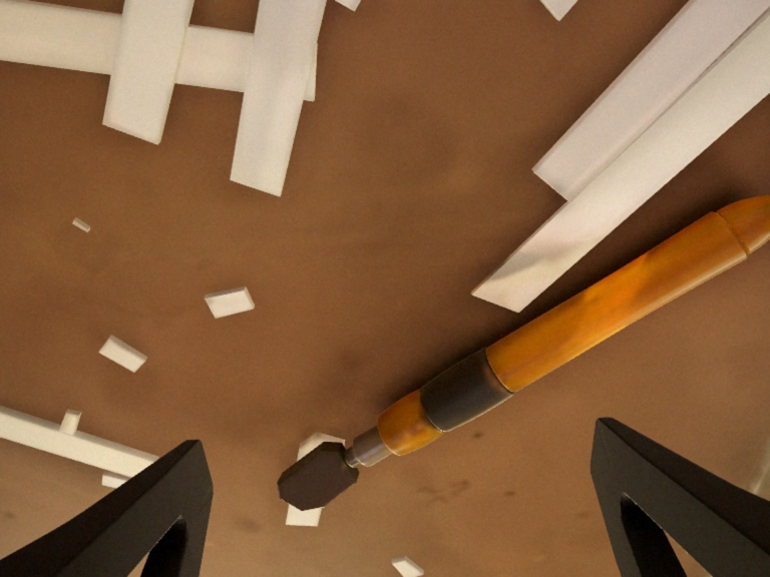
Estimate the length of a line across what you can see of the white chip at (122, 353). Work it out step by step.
True size ≈ 1.2 cm
Edges: (105, 343), (141, 365)
Size in the image = sqrt((141 - 105)^2 + (365 - 343)^2) = 42 px
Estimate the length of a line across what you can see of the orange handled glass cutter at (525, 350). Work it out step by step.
True size ≈ 1.4 cm
Edges: (514, 330), (541, 376)
Size in the image = sqrt((541 - 514)^2 + (376 - 330)^2) = 53 px
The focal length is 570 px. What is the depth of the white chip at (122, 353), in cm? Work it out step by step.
Distance = focal length * true size / size in the image = 570 * 1.2 / 42 = 16.3 cm
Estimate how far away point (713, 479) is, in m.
0.081
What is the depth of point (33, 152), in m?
0.137
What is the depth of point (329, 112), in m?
0.131
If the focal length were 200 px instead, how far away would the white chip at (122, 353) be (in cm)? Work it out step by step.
Distance = focal length * true size / size in the image = 200 * 1.2 / 42 = 5.7 cm
